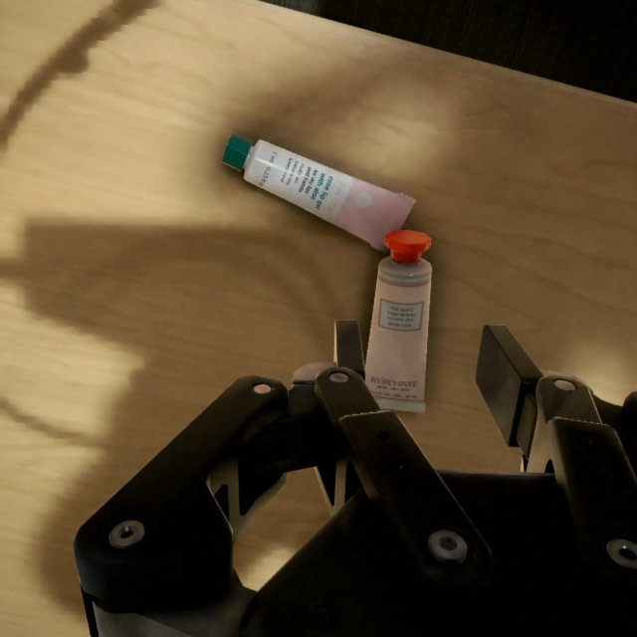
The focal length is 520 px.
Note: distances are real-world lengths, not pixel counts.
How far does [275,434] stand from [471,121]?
0.138 metres

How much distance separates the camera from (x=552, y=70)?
86.5 cm

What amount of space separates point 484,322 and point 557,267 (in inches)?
1.43

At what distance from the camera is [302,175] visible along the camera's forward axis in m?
0.184

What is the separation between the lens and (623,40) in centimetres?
84.6

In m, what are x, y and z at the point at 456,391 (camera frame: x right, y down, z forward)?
(0.062, 0.033, 0.231)

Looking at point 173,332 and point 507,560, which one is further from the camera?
point 173,332

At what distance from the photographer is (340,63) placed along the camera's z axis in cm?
18.2

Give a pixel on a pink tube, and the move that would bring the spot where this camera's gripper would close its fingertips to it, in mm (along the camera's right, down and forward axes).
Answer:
(409, 316), offset (2, -11, 27)

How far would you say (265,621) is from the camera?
69 mm

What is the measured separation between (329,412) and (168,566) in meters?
0.047

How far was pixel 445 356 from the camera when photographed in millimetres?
225

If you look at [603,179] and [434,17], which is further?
[434,17]

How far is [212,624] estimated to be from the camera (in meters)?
0.075

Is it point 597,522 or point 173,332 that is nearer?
point 597,522

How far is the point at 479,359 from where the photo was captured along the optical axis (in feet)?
0.558

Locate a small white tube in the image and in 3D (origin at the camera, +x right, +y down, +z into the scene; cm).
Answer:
[260,164], at (-2.0, -5.4, 18.0)

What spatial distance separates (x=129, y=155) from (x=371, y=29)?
0.788 meters

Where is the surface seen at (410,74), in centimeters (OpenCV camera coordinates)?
(3.3, -8.7, 18.3)
